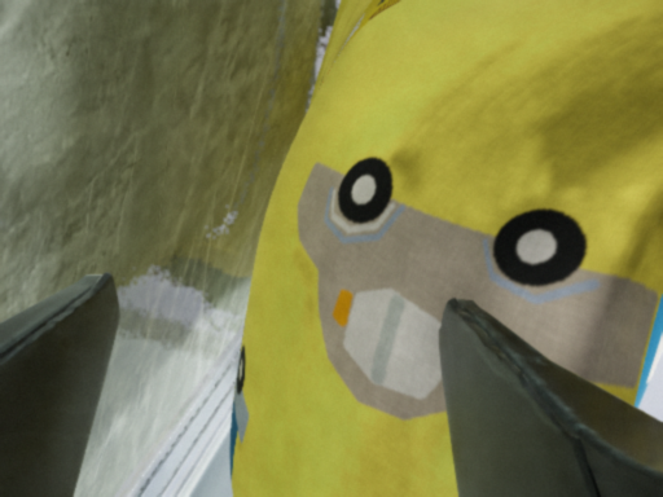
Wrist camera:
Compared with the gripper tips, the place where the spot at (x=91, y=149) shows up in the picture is higher.
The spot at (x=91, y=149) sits 14.1 cm from the gripper's fingertips.
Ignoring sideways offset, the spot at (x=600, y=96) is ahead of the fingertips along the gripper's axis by 3.4 cm.
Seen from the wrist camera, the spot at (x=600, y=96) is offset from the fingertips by 6.4 cm to the right.
